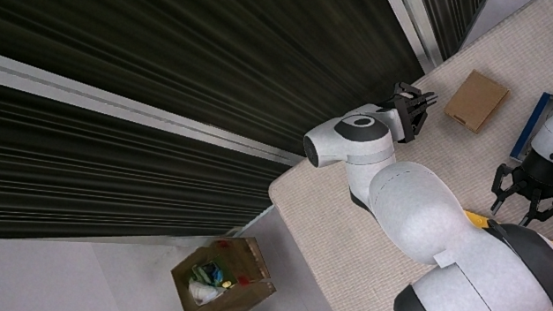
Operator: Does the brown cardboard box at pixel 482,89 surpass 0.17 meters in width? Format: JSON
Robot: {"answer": false}
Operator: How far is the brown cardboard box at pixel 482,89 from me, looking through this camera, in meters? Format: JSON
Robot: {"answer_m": 1.169}
